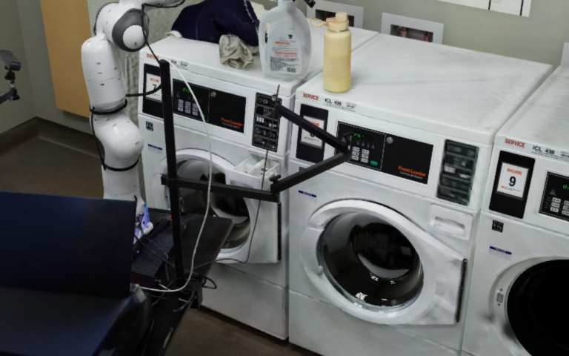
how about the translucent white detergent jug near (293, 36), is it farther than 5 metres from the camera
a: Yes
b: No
b
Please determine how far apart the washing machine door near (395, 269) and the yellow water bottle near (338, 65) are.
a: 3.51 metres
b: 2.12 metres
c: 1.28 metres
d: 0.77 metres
d
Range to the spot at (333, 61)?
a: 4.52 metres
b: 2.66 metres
b
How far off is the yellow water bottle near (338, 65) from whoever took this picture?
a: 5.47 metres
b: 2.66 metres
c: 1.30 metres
b
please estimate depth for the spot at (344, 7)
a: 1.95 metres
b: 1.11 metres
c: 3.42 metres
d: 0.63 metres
c
